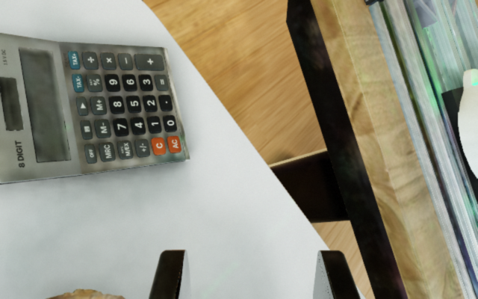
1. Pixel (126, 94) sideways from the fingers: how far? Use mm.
Left by 93 mm
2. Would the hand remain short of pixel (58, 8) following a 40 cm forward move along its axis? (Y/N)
N
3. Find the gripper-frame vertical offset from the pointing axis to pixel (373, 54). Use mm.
Down by 33 mm
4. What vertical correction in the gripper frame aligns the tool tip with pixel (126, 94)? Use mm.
Down by 19 mm
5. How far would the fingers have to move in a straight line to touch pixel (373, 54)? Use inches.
Around 17.4 in
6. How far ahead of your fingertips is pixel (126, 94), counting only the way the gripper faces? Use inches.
Around 8.4 in
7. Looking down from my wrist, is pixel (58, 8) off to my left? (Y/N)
Y
